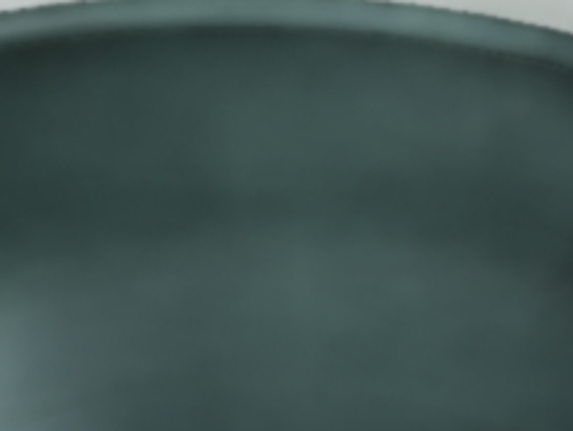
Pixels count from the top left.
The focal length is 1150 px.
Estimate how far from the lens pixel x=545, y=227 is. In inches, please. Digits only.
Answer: 4.9
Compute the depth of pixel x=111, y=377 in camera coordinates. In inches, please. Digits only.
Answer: 5.3
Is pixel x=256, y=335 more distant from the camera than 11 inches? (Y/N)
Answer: N
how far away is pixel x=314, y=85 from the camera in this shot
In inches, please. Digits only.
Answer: 4.4
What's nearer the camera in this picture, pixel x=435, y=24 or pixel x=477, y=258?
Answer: pixel x=435, y=24
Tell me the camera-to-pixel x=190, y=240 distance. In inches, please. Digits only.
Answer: 5.2
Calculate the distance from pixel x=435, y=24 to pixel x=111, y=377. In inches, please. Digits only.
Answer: 2.4
